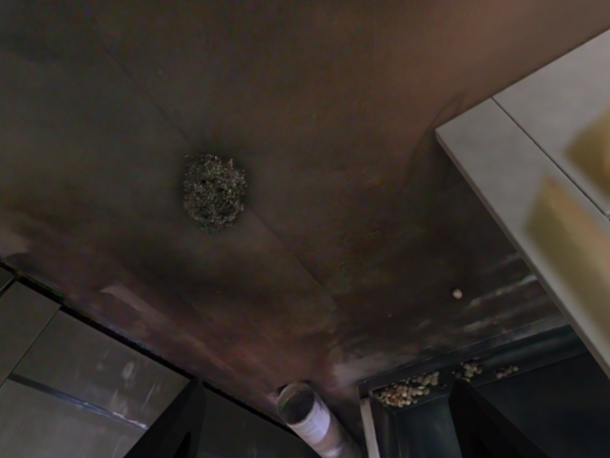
Q1. The pipe at (329, 434) — depth? Reply in plain English.
A1. The pipe at (329, 434) is at a depth of 49.0 cm.

Q2. The point at (504, 425) — depth? Reply in plain English.
A2. The point at (504, 425) is at a depth of 8.5 cm.

Q3. The point at (134, 389) — depth? Reply in plain English.
A3. The point at (134, 389) is at a depth of 36.8 cm.

